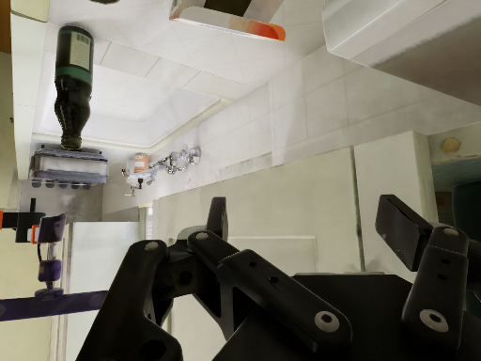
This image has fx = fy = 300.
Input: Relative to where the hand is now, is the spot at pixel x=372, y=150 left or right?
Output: right
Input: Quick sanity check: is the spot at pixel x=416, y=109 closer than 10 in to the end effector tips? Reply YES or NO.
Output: NO
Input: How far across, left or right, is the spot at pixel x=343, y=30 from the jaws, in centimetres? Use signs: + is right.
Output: 4.8
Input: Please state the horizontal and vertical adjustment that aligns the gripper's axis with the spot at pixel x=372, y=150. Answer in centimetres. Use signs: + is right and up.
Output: (6.7, 1.3)
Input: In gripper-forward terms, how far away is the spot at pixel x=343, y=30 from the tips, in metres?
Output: 0.100
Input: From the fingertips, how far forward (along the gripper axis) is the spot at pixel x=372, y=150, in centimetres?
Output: 6.1
